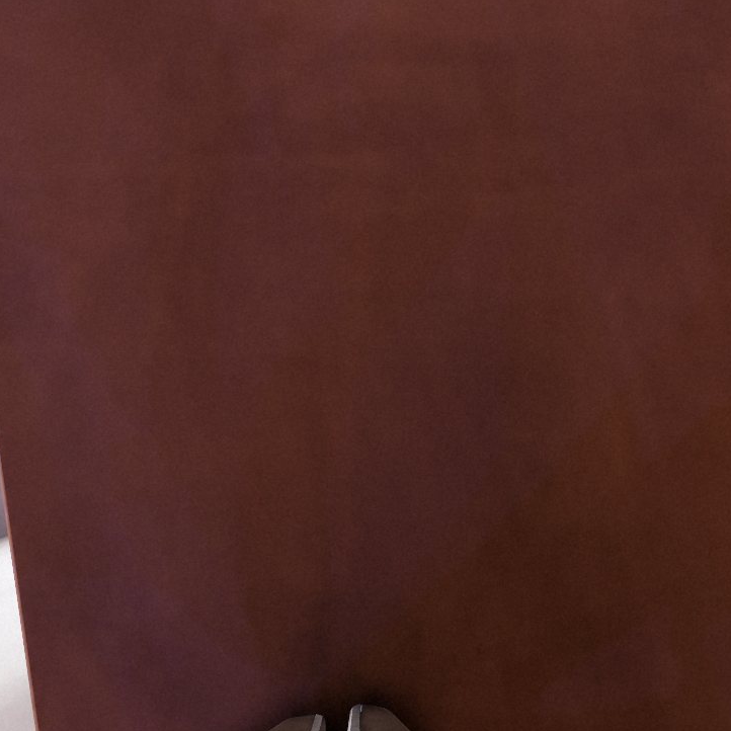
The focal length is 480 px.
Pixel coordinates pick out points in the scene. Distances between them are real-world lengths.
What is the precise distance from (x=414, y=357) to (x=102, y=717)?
0.06 meters

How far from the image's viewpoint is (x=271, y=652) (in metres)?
0.06

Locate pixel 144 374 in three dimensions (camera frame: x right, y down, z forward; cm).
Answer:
(-2.9, 0.1, 6.2)

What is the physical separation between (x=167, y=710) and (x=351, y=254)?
0.06 meters

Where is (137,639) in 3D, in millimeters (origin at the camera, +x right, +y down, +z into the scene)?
(-29, 35, 60)

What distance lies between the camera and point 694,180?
65 millimetres

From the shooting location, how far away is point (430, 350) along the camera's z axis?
0.06 meters

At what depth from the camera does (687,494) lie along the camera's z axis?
6.3 centimetres

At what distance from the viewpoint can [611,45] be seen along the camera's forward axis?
0.214 feet

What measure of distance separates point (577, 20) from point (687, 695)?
0.09m

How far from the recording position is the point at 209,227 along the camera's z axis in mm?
63

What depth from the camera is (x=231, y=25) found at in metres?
0.06

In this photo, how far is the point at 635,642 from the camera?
62 mm

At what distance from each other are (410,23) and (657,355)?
5.5 cm

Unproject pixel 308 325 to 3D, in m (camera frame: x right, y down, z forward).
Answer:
(-0.008, -0.005, 0.062)

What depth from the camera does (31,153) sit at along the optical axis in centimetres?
6.2

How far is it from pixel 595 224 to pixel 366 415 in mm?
40

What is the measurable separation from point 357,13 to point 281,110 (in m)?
0.02
